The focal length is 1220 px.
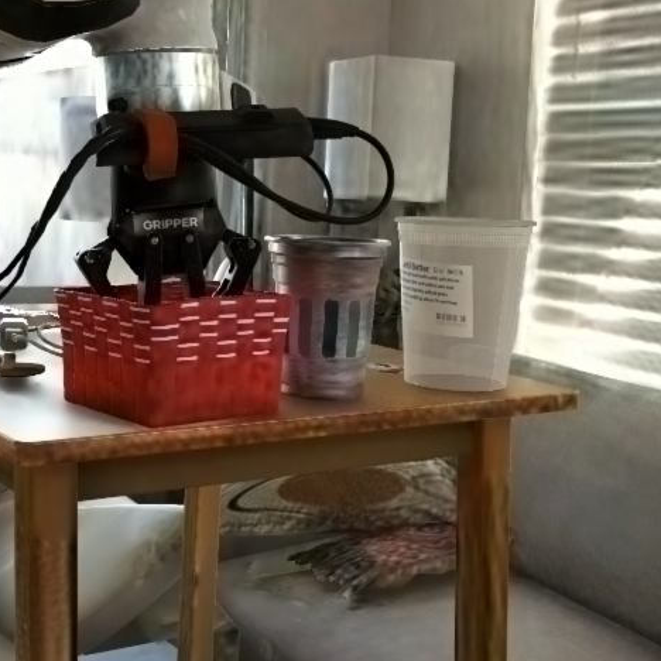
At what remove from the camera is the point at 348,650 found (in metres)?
1.952

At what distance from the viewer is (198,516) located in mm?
1483

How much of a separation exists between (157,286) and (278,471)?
184 millimetres

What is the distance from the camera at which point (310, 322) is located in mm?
932

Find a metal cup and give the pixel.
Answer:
(326, 350)

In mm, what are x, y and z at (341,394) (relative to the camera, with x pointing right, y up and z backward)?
(8, -50, -945)

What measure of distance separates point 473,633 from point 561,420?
118.2 cm

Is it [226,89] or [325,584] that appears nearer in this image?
[226,89]

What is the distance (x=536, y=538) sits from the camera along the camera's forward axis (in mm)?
2205

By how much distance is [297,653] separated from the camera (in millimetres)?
1960

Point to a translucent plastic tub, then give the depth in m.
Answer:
(458, 287), 0.988 m

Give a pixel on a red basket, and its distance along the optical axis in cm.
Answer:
[181,355], 81.5 cm

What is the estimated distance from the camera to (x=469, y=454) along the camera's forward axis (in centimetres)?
106.0

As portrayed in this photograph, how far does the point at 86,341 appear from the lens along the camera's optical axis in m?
0.857

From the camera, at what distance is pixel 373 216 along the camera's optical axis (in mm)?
813

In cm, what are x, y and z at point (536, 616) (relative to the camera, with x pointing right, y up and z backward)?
(34.1, -47.7, -204.9)

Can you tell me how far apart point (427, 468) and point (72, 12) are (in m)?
1.674

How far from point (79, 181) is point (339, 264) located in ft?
5.447

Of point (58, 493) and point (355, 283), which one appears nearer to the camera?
point (58, 493)

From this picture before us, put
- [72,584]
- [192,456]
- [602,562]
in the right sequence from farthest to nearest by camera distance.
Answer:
[602,562] → [192,456] → [72,584]
